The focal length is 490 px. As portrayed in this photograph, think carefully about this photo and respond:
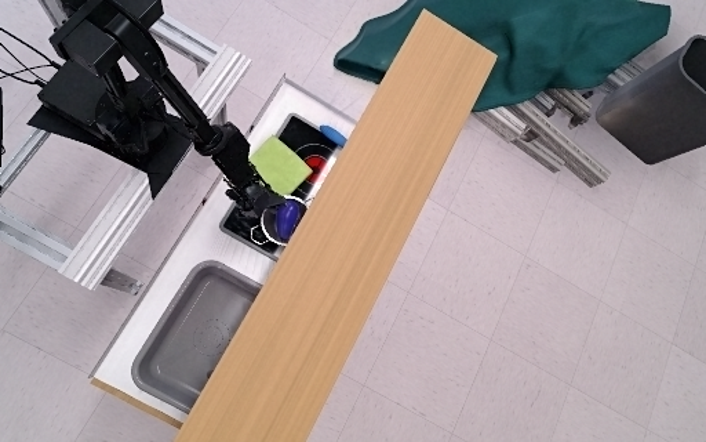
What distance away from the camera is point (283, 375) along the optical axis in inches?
18.75

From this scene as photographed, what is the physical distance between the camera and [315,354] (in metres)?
0.487

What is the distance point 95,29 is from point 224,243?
0.473 meters

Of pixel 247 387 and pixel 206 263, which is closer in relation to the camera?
pixel 247 387

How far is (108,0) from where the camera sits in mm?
459

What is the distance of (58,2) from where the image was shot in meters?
1.088

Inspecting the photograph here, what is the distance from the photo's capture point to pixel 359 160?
539 millimetres

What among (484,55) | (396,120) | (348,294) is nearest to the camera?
(348,294)

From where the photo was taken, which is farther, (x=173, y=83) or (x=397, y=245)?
(x=173, y=83)

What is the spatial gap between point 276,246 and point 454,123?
459mm

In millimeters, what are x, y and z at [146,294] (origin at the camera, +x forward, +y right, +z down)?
(853, -359, 128)

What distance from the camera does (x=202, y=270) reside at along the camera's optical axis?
0.881 metres

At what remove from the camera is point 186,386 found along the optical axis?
886mm

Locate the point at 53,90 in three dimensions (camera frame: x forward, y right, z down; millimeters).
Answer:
(787, -481, -209)

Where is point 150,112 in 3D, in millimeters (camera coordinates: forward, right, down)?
(782, -322, -173)

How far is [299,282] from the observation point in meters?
0.498

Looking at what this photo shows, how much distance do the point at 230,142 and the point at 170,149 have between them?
0.257 meters

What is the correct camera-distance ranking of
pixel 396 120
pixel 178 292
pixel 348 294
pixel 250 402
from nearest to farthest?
pixel 250 402 < pixel 348 294 < pixel 396 120 < pixel 178 292

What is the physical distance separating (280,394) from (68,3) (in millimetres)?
437

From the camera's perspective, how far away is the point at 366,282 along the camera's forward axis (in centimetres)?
51.3

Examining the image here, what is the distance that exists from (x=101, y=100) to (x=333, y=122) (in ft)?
1.383

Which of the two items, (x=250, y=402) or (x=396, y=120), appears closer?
(x=250, y=402)

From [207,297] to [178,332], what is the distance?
7.9 cm
